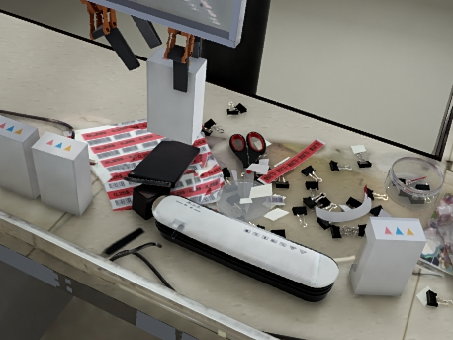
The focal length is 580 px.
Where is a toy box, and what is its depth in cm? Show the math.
Pixel: (185, 110)
Edges: (147, 93), (203, 97)
Span in the image = sqrt((203 - 147)^2 + (97 - 93)^2) = 56 px
Real span ≈ 8.9 cm
Depth = focal length * real span / span in the image = 580 * 8.9 / 56 = 92.2 cm
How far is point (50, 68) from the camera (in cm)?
136.3
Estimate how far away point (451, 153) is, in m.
1.234
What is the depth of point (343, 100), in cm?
269.3
